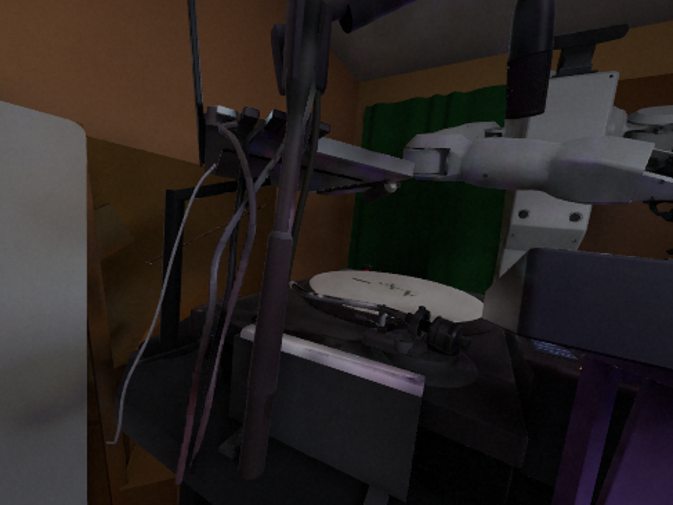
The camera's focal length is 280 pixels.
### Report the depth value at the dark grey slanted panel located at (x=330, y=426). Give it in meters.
0.240

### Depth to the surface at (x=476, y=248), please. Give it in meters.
2.117

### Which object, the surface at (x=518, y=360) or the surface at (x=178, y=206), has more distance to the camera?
surface at (x=178, y=206)

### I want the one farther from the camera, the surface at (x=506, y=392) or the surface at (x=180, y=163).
surface at (x=180, y=163)

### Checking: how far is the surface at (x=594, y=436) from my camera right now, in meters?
0.166

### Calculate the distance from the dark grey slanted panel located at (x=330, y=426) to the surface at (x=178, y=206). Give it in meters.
0.346

